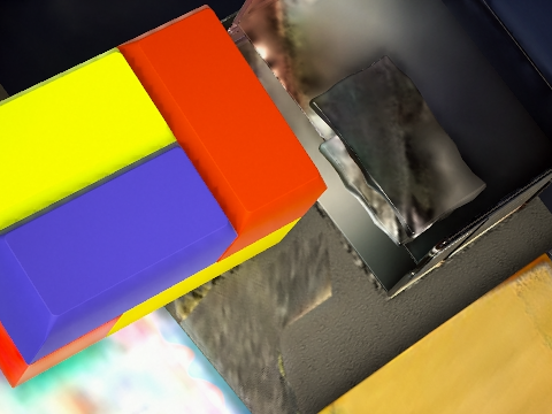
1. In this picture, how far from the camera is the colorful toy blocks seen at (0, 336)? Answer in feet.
5.8 feet
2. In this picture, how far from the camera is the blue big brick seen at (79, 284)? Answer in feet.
5.6 feet
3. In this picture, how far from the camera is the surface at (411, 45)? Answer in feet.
6.4 feet
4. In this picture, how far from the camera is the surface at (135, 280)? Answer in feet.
5.6 feet
